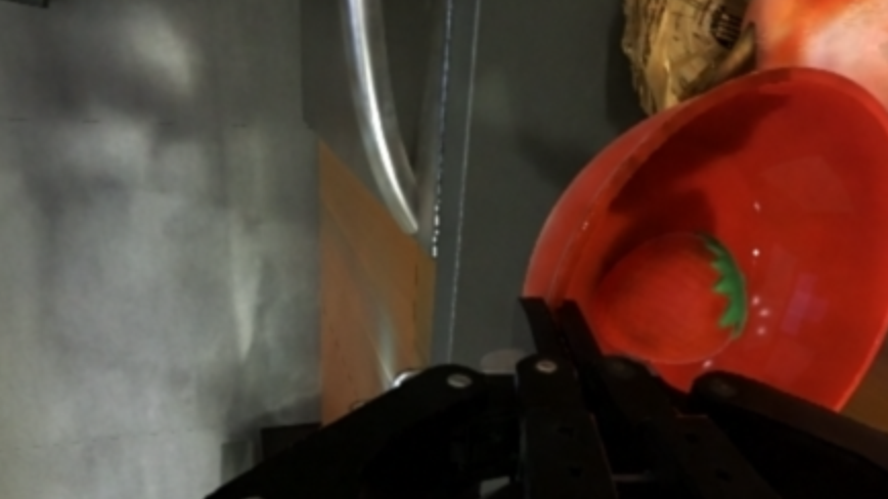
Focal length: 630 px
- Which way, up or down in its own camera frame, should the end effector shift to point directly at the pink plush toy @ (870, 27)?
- up
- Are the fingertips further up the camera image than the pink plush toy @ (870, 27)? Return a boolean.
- false
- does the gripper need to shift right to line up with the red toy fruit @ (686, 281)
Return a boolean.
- true
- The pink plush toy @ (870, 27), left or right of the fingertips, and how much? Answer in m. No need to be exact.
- 0.15 meters to the right
